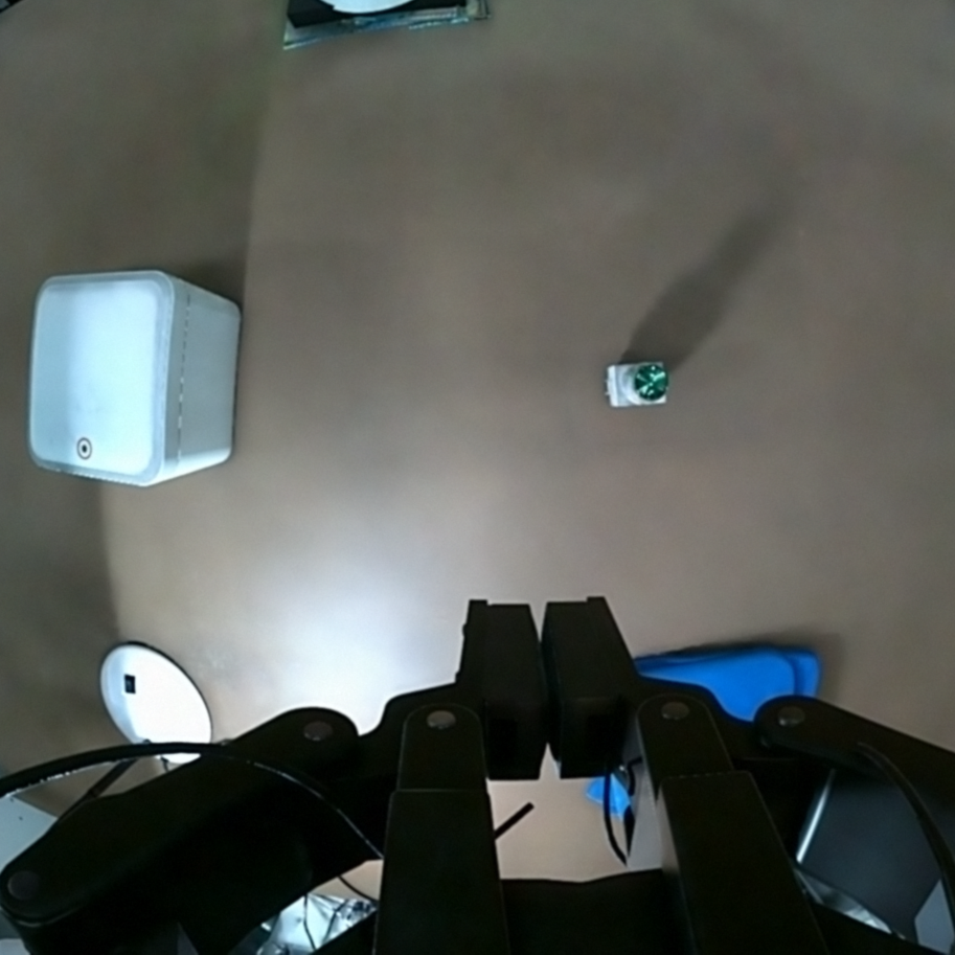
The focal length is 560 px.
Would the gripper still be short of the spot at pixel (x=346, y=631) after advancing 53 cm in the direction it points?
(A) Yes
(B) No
B
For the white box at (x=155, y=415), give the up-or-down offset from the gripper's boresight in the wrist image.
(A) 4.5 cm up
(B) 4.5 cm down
A
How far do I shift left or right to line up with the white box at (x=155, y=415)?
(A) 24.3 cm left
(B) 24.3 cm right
A
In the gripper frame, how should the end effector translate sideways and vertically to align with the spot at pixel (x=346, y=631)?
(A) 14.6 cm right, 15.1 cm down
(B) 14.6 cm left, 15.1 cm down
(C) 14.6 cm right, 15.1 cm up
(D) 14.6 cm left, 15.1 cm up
B
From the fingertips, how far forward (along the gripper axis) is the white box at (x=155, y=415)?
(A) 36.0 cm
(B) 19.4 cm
B
